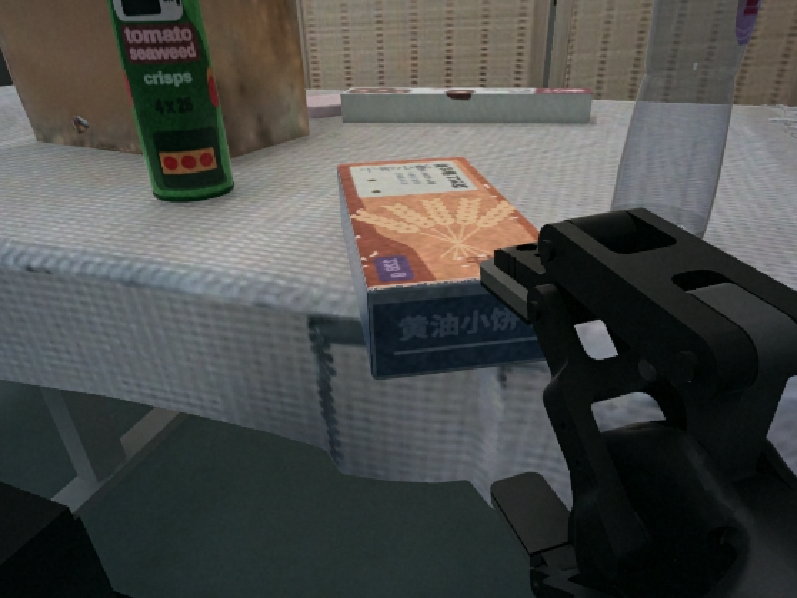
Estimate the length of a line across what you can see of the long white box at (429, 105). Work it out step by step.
Real size ≈ 31.7 cm
Edge pixels: (341, 105), (590, 105)
Size in the image = 590 - 341 = 249 px
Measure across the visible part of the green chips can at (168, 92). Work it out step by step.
Real size ≈ 6.5 cm
Edge pixels: (130, 101), (215, 83)
Size in the image = sqrt((215 - 130)^2 + (101 - 83)^2) = 87 px
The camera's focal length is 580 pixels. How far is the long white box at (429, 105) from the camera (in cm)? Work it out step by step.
Depth = focal length * real size / size in the image = 580 * 31.7 / 249 = 73.8 cm
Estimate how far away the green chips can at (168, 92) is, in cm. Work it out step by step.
Depth = focal length * real size / size in the image = 580 * 6.5 / 87 = 43.3 cm
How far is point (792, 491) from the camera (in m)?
0.100
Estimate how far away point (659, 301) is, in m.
0.099
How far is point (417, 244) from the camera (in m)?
0.272
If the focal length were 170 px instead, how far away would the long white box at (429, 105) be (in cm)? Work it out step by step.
Depth = focal length * real size / size in the image = 170 * 31.7 / 249 = 21.6 cm
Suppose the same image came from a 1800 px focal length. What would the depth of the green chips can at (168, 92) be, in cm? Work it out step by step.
Depth = focal length * real size / size in the image = 1800 * 6.5 / 87 = 134.5 cm
